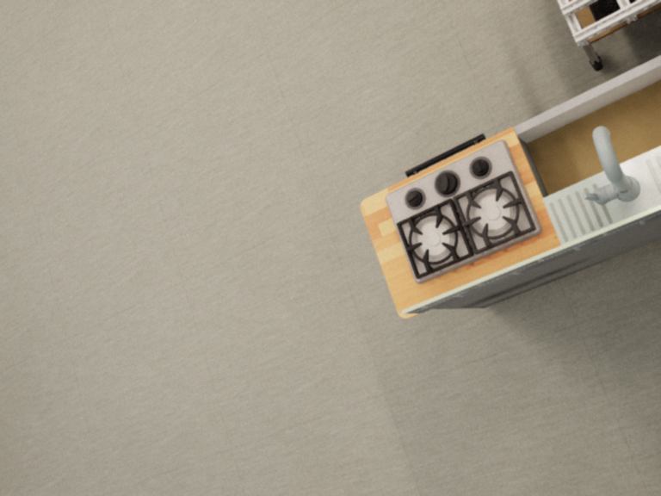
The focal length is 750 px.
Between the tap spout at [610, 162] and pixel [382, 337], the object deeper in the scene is pixel [382, 337].
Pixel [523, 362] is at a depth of 2.08 meters.
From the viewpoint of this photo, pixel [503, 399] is 2.10 meters away.
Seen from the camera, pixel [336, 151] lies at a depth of 2.39 meters.
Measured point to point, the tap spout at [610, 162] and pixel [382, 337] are 1.13 meters apart.
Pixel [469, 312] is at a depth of 2.16 meters.
